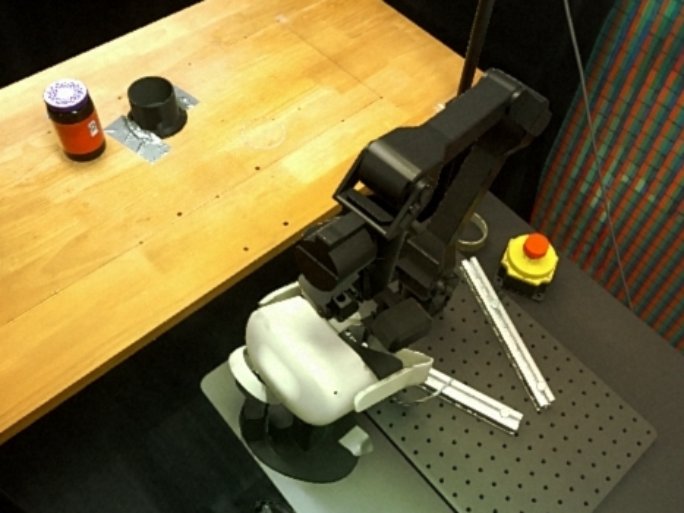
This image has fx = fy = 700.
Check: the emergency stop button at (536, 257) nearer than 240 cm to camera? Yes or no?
yes
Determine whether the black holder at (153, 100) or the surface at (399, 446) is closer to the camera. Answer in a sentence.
The surface at (399, 446) is the nearer one.
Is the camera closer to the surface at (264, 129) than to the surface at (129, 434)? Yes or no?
yes
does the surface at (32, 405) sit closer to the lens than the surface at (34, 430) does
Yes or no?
yes
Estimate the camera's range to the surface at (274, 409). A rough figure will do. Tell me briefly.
102 cm or so.
